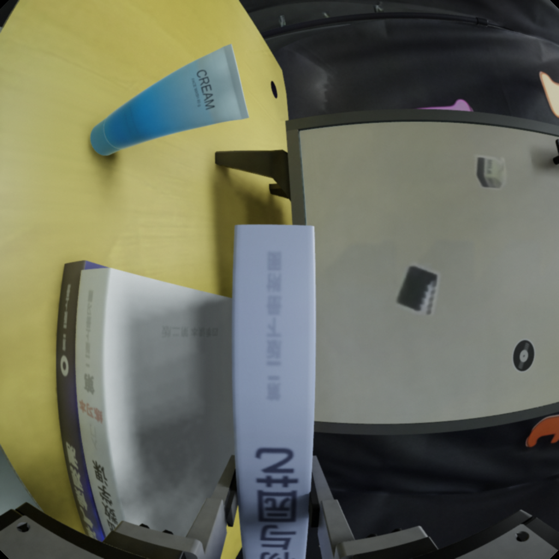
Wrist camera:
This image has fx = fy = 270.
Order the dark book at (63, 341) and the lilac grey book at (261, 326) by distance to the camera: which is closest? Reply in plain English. Between the dark book at (63, 341) and the lilac grey book at (261, 326), the one more in the foreground is the lilac grey book.
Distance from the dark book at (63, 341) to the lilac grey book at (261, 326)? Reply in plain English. Between the lilac grey book at (261, 326) and the dark book at (63, 341), the distance is 144 mm.
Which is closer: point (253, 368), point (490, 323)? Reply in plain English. Between point (253, 368) and point (490, 323), the one that comes first in depth is point (253, 368).
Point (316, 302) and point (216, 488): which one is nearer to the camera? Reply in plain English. Of point (316, 302) and point (216, 488), the camera is closer to point (216, 488).
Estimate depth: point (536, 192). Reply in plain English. The estimated depth of point (536, 192) from the camera is 205 mm.
